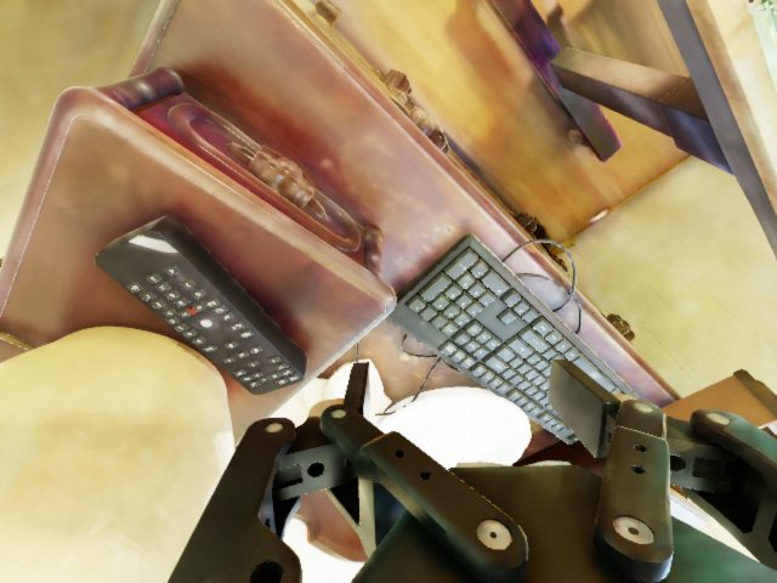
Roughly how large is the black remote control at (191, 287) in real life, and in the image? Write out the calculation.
Actual span ≈ 16.0 cm
Opposite edges: (126, 233), (303, 379)
Apparent span = √((303 - 126)² + (379 - 233)²) = 229 px
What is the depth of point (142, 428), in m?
0.208
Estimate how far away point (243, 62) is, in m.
0.281
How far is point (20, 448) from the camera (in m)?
0.168
